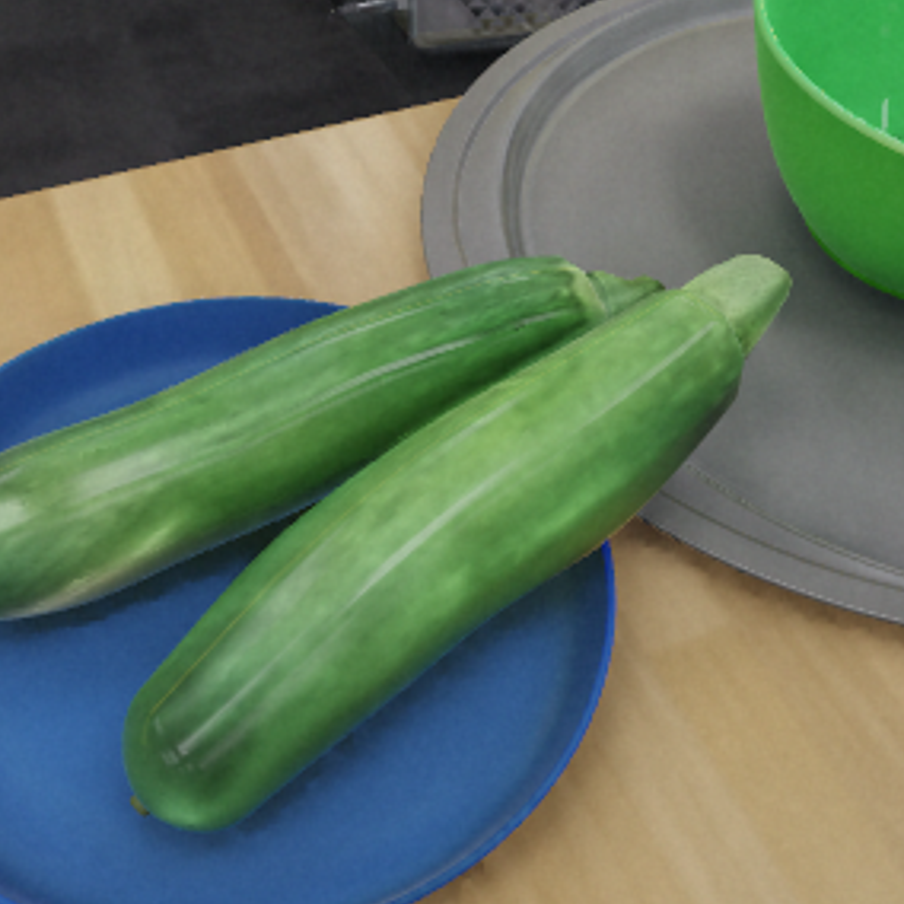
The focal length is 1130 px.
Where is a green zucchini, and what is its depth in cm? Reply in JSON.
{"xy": [469, 552], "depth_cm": 23.9}
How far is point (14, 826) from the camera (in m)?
0.25
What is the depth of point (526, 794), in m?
0.24
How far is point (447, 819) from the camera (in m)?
0.25
